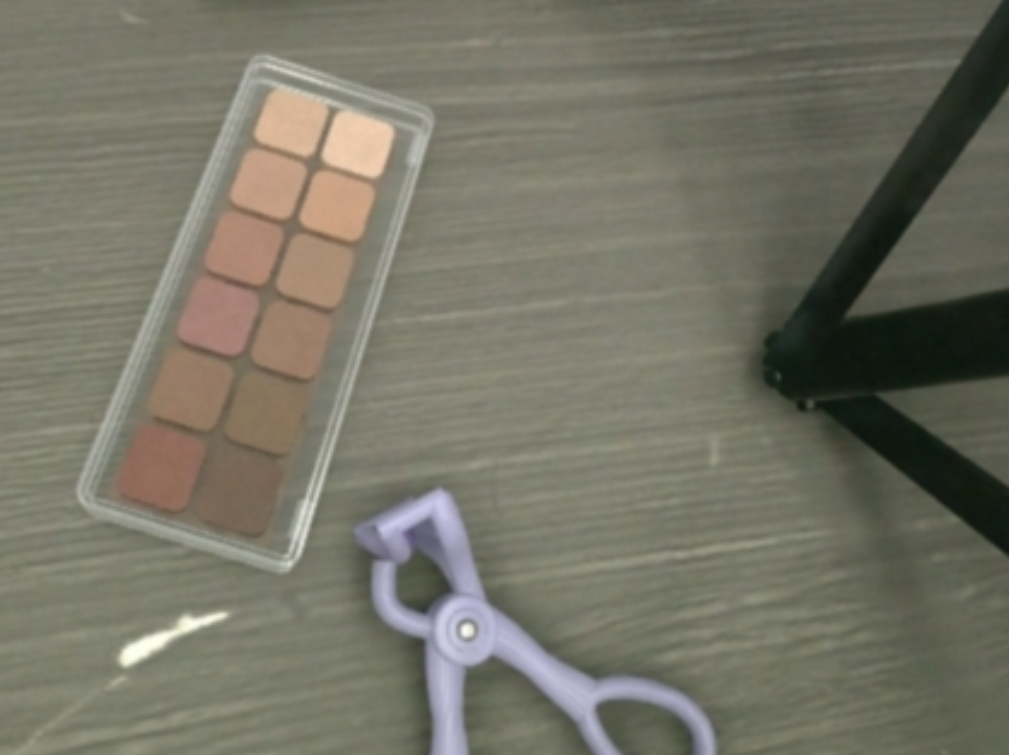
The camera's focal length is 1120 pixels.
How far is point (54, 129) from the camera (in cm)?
29.6
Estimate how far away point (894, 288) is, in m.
0.316
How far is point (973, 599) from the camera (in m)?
0.282
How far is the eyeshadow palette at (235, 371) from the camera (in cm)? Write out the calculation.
Actual size: about 12.7 cm
Edge pixels: (182, 542), (328, 75)
Size in pixels = sqrt((328 - 182)^2 + (542 - 75)^2) = 489 px
Depth = focal length * actual size / size in pixels = 1120 * 12.7 / 489 = 29.1 cm
